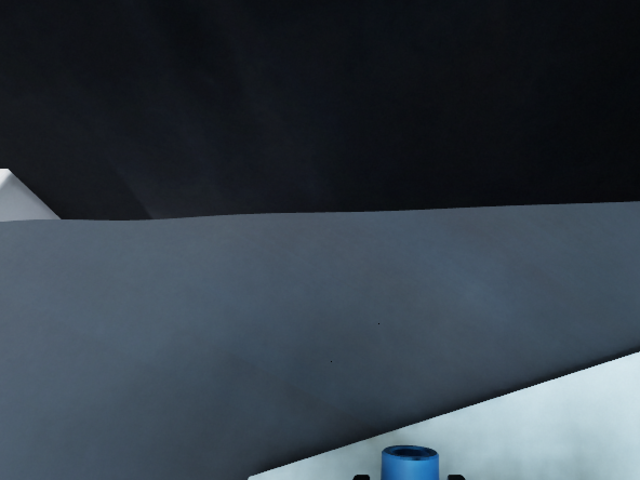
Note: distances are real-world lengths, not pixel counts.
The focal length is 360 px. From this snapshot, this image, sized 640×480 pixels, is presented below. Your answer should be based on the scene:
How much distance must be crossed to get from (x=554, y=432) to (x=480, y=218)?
0.393 ft

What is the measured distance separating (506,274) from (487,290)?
0.02m

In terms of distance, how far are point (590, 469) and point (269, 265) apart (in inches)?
6.76

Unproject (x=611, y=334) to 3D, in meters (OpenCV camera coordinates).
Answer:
(0.144, 0.047, 0.152)

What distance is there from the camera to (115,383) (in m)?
0.19

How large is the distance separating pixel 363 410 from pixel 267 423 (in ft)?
0.13

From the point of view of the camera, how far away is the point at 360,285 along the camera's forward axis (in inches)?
7.65

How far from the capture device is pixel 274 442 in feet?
0.51

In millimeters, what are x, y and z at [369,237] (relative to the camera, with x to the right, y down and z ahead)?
(35, -2, 214)

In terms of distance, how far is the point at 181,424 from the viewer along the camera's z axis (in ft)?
0.55

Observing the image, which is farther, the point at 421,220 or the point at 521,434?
the point at 421,220

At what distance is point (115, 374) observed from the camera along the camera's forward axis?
18.9 cm

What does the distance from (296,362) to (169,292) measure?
0.08 meters

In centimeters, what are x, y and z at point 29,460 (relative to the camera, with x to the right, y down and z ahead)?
(-10.8, 8.6, 17.3)

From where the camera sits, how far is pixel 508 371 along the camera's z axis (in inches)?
6.01

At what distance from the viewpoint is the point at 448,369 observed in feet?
0.52

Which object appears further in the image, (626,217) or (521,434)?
(626,217)

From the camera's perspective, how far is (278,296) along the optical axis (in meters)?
0.20

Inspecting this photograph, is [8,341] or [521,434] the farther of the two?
[8,341]

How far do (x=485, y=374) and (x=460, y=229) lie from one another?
0.09 m

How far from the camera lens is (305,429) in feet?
0.52
